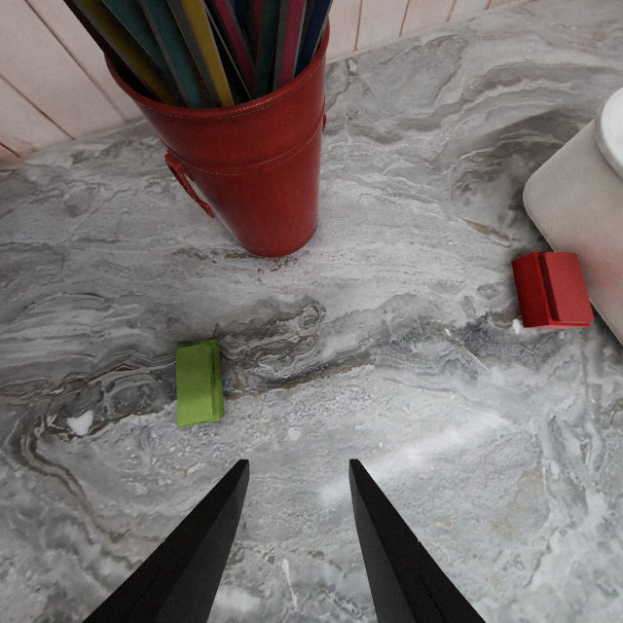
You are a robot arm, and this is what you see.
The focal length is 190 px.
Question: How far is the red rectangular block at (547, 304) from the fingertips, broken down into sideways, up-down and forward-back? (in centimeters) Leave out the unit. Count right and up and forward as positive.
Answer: [19.7, 7.1, 7.3]

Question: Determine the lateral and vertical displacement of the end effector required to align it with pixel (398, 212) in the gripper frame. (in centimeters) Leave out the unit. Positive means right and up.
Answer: [9.5, 16.1]

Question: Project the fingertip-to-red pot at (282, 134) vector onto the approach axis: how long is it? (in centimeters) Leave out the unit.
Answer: 1.7

